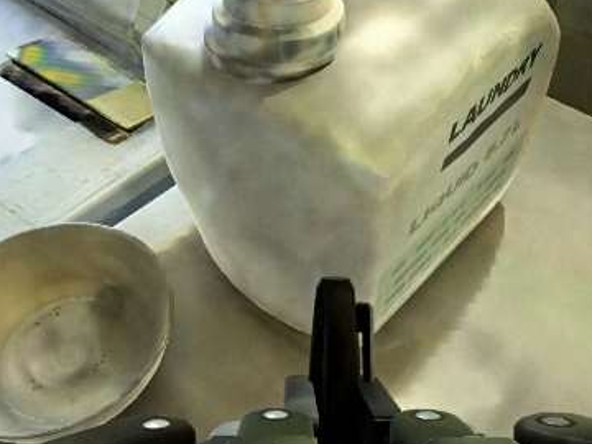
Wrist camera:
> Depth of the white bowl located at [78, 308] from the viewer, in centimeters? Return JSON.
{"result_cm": 39.4}
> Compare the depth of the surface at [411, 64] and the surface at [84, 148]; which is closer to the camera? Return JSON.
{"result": "surface at [411, 64]"}
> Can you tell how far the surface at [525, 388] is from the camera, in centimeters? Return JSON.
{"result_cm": 37.2}
